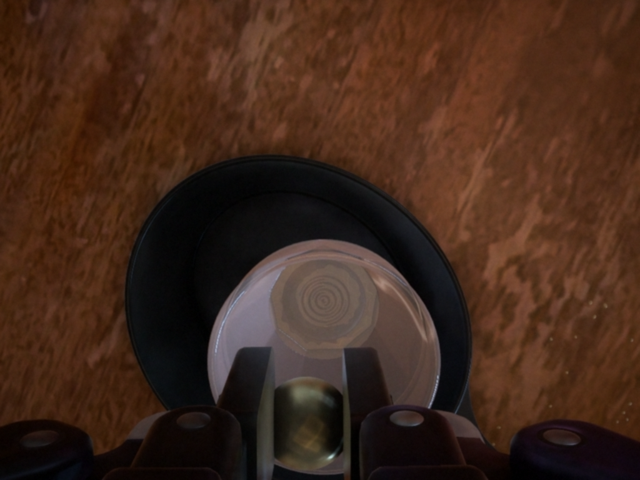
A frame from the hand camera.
<question>what is distance of the spot at pixel (249, 128) to the camera</question>
<answer>Approx. 0.221 m</answer>
<question>what is distance of the small shiny ball at (295, 425) to the camera</question>
<answer>Approx. 0.136 m</answer>
<question>what is distance of the spot at pixel (40, 324) to the camera</question>
<answer>Approx. 0.230 m</answer>
<question>what is distance of the spot at pixel (611, 18) to the camera</question>
<answer>Approx. 0.215 m</answer>
<question>what is distance of the spot at pixel (111, 213) to the camera</question>
<answer>Approx. 0.225 m</answer>
<question>what is distance of the spot at pixel (71, 344) to the camera</question>
<answer>Approx. 0.231 m</answer>
<question>How far from the small shiny ball at (295, 425) is the spot at pixel (71, 344)?</question>
<answer>Approx. 0.119 m</answer>
